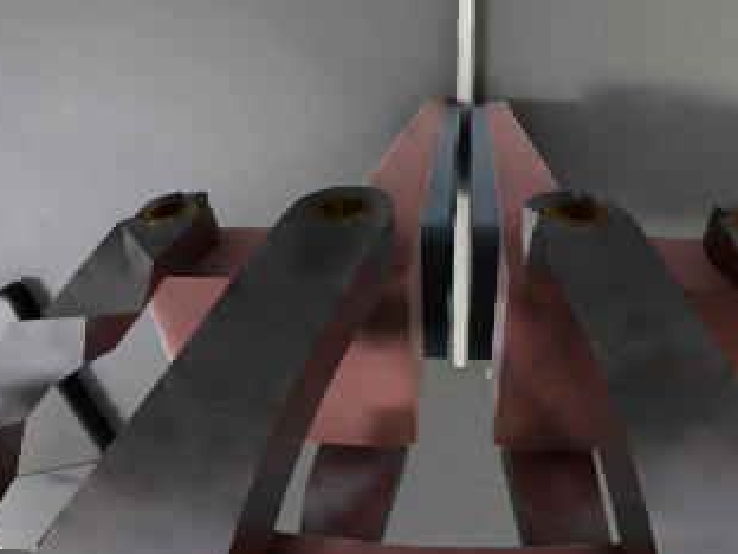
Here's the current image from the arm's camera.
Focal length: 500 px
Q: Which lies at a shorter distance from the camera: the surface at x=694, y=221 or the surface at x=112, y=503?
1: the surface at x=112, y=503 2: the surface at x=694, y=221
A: 1
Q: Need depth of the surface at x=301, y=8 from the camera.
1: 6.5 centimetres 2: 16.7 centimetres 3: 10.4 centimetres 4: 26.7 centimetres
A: 3
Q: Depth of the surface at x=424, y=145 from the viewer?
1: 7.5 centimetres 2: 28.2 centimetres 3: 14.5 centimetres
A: 1
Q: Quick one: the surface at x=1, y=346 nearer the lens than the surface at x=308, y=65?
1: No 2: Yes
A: 2
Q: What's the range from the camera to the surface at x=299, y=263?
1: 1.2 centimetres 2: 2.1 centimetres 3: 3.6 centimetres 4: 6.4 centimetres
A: 3
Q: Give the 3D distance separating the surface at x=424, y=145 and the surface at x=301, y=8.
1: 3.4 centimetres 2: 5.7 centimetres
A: 2
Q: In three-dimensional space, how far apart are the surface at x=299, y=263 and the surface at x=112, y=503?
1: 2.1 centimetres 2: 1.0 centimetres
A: 1
